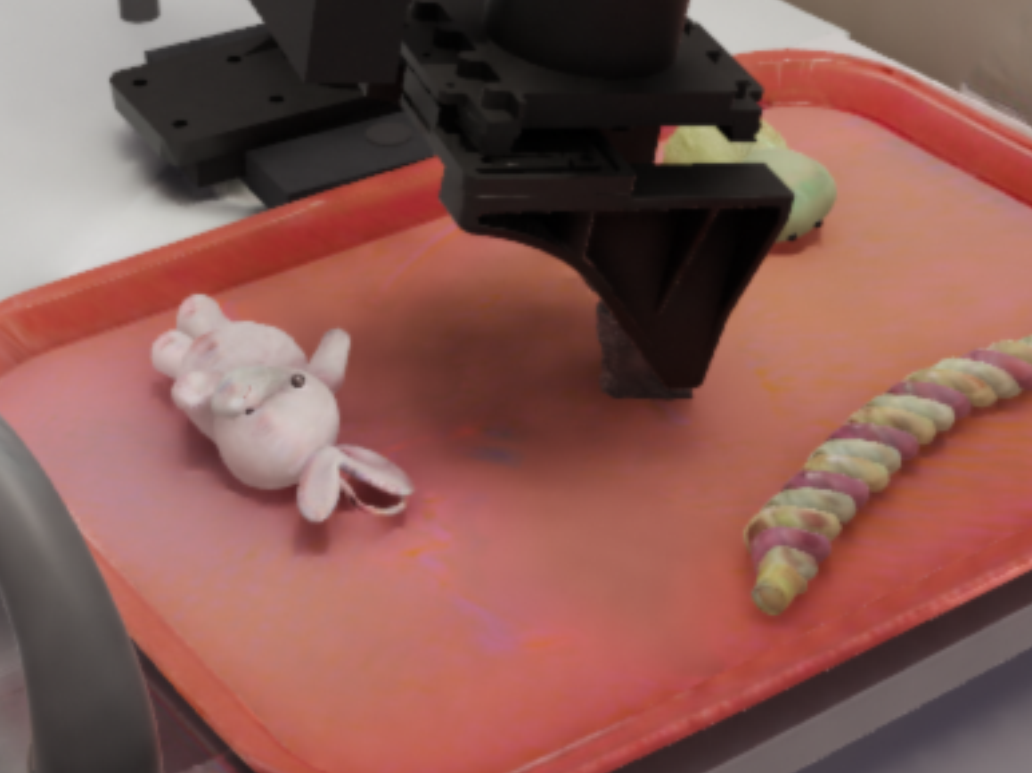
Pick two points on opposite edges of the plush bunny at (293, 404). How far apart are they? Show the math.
Real size ≈ 5.2 cm
Edge pixels: (224, 461), (347, 361)
Apparent size = √((347 − 224)² + (461 − 361)²) = 159 px
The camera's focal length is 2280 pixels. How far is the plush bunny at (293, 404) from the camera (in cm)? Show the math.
Depth = focal length × real size / apparent size = 2280 × 5.2 / 159 = 74.6 cm
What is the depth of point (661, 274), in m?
0.671
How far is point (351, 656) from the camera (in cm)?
63.7
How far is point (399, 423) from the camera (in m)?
0.726
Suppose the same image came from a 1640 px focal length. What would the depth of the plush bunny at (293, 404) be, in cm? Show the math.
Depth = focal length × real size / apparent size = 1640 × 5.2 / 159 = 53.6 cm
